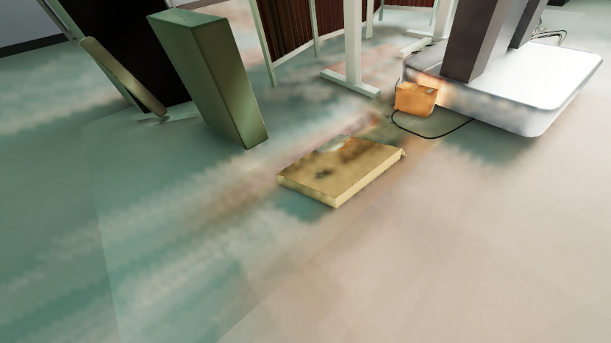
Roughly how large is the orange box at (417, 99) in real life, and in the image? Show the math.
True size ≈ 18.7 cm
Endpoints: (396, 94), (434, 104)
Apparent size = √((434 − 396)² + (104 − 94)²) = 39 px
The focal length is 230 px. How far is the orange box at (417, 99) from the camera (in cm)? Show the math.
Depth = focal length × true size / apparent size = 230 × 18.7 / 39 = 110.3 cm
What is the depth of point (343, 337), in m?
0.57
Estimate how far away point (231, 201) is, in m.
0.90
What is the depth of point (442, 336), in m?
0.56
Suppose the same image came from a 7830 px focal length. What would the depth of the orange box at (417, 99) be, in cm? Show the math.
Depth = focal length × true size / apparent size = 7830 × 18.7 / 39 = 3754.4 cm
